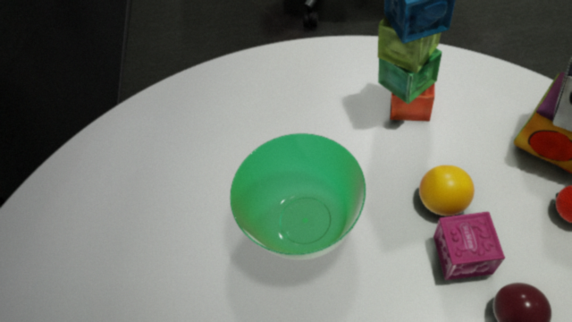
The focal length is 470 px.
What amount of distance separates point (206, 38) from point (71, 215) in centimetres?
135.8

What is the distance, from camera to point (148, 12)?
6.609ft

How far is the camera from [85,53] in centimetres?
152.3

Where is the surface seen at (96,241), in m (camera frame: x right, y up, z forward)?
(-0.251, -0.107, 0.616)

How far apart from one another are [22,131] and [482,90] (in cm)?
100.6

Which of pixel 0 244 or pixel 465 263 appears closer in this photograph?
pixel 465 263

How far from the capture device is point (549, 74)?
1551 mm

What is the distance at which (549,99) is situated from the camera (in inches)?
21.11

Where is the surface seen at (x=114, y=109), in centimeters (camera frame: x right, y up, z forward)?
(-27.0, 8.1, 73.7)

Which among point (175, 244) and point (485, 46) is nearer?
point (175, 244)

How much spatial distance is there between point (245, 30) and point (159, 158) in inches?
51.21

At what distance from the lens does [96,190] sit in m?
0.66

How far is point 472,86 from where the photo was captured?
662 millimetres

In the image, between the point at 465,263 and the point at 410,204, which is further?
the point at 410,204

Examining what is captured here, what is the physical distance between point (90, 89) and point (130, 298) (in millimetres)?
1119

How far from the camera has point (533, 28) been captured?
5.467ft

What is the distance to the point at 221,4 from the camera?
77.65 inches
